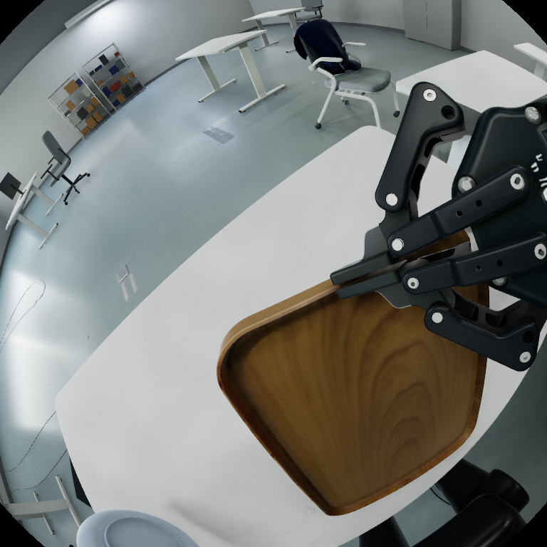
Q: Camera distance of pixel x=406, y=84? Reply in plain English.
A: I'd estimate 22.5 inches.
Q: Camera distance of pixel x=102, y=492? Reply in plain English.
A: I'd estimate 12.2 inches.
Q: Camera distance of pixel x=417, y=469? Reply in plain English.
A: I'd estimate 8.2 inches.
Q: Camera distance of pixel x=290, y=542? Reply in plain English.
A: I'd estimate 8.5 inches.
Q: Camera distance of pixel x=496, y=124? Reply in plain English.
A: I'd estimate 2.0 inches.
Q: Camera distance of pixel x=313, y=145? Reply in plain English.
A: I'd estimate 63.6 inches.
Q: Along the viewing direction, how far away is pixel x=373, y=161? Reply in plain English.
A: Around 18.2 inches.
